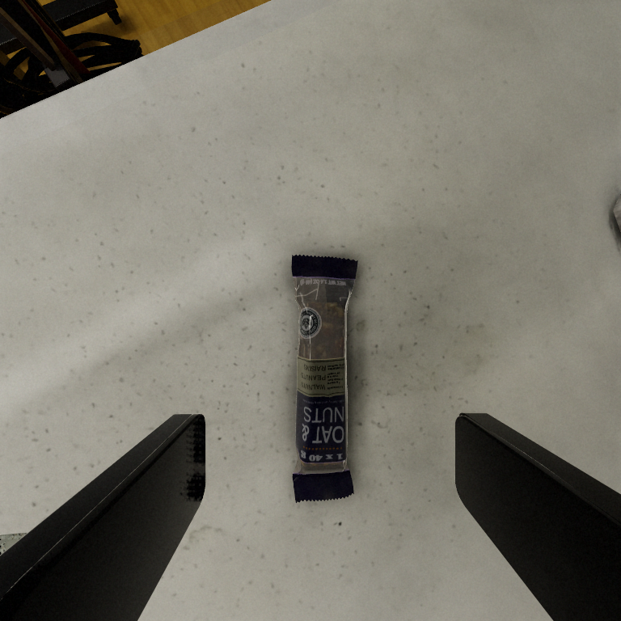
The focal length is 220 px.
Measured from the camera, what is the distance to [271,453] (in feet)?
0.511

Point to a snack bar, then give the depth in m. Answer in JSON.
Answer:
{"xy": [327, 284], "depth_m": 0.147}

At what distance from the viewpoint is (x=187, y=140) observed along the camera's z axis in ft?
0.485

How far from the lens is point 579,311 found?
189mm

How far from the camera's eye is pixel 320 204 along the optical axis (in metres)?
0.160

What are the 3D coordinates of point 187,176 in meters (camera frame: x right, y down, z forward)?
(-0.083, -0.090, 0.148)

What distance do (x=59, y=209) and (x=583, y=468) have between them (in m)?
0.446

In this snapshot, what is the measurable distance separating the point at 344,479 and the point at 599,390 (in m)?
0.237

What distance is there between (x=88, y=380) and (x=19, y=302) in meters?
0.063

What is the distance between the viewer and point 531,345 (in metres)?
0.183

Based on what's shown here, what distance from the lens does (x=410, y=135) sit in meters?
0.168

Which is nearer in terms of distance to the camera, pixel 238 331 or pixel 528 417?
pixel 238 331

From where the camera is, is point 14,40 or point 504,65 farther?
point 14,40

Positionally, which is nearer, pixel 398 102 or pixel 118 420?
pixel 118 420

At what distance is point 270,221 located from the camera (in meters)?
0.155

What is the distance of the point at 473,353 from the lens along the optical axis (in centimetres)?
17.6

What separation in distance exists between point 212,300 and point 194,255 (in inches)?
1.29

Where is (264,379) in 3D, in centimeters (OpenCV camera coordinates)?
(-3.3, 4.9, 15.5)
